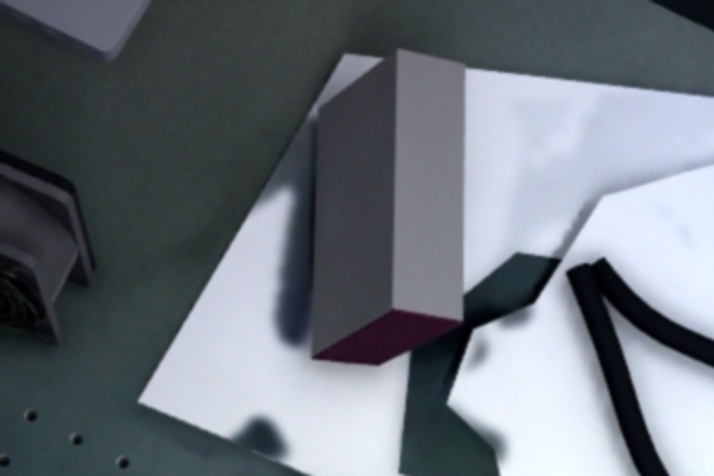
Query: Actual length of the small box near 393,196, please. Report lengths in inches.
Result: That's around 5.8 inches.
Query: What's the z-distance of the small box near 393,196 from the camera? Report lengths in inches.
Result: Somewhere near 46.1 inches.
